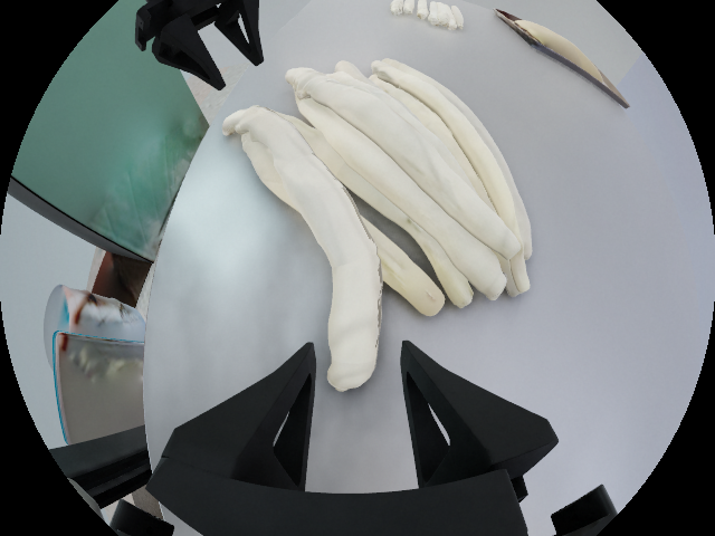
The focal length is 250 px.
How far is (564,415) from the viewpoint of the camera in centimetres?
16.8

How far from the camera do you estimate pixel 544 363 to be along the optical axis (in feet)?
0.610

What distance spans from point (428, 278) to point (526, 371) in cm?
14.0

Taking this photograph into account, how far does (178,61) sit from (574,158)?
1.785 ft

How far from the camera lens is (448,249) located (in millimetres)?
183

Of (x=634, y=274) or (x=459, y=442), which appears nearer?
(x=459, y=442)

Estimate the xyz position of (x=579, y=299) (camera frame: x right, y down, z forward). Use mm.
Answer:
(259, 37, 205)

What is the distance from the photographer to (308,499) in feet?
0.089

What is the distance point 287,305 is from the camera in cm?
19.8

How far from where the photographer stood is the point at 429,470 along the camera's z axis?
67 mm

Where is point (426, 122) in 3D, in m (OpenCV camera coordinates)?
(0.077, -0.163, 0.236)

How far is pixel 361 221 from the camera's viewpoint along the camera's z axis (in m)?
0.176

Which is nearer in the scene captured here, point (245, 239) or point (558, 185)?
point (245, 239)

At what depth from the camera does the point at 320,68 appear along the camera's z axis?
0.299 m

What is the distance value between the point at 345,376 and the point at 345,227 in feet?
0.331

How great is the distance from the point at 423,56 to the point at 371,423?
21.64 inches

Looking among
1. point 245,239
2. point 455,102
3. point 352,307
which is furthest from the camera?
point 455,102
